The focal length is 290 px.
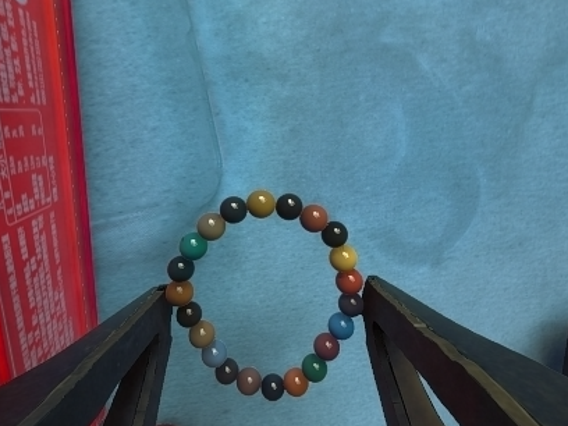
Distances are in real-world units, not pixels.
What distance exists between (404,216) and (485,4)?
0.099m

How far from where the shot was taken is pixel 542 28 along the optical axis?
0.436 ft

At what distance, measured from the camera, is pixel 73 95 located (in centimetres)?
11.1

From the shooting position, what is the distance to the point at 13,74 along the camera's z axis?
0.081 metres

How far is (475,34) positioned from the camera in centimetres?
12.9

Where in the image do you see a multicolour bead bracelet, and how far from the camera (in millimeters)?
[251, 382], 95 millimeters

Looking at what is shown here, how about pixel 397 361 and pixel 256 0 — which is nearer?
pixel 397 361

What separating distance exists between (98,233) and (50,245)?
0.029 meters

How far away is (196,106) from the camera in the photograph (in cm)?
12.3

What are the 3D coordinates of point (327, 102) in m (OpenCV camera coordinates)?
(0.019, -0.051, 0.130)

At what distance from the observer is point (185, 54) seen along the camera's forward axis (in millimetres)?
116

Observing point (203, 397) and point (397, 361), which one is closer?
point (397, 361)

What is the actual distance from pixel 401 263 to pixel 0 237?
0.169m

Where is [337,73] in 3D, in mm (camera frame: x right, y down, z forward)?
(23, -63, 127)

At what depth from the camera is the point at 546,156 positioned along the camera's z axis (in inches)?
6.07

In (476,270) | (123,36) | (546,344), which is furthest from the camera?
(546,344)

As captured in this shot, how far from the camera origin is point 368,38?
4.87 inches
